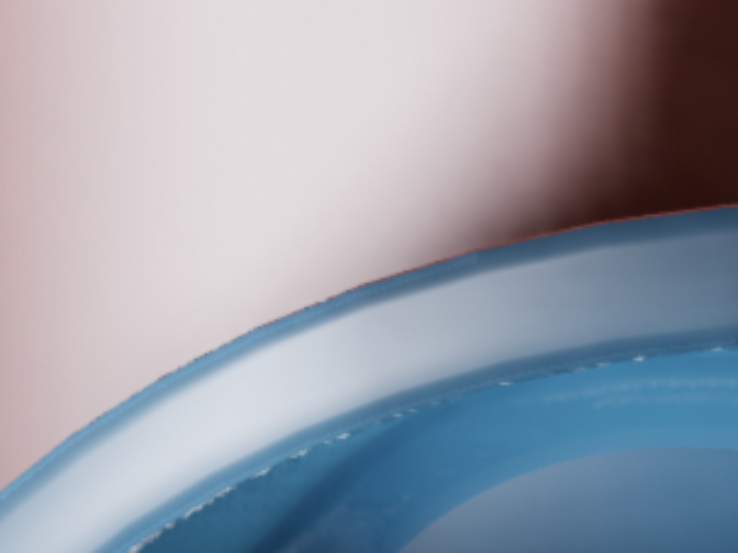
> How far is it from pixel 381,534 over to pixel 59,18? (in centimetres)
~4.9 cm.
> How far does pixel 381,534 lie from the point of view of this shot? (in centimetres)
~11.2 cm.
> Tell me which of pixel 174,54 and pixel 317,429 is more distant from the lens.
Pixel 174,54.
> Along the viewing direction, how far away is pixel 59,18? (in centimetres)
~11.3 cm.
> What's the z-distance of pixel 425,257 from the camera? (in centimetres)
~11.2 cm.
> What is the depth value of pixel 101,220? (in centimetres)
~11.5 cm.
